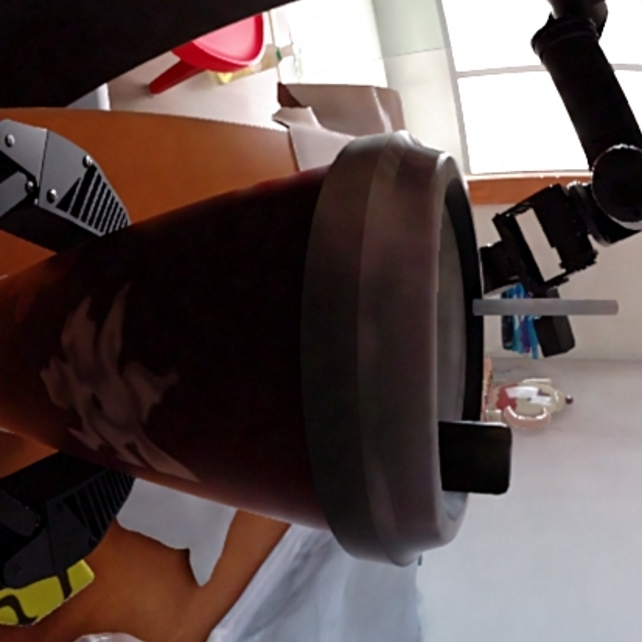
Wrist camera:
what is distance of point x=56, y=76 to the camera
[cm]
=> about 33.1 centimetres
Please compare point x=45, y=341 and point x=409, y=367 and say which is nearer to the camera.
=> point x=409, y=367
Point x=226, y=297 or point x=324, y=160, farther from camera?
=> point x=324, y=160
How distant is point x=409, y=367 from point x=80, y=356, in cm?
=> about 7.2 centimetres
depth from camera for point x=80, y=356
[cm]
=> about 9.3 centimetres
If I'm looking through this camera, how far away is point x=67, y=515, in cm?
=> about 10.9 centimetres
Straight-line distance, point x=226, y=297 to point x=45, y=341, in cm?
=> about 5.8 centimetres
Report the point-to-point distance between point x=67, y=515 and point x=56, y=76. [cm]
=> about 38.3 centimetres
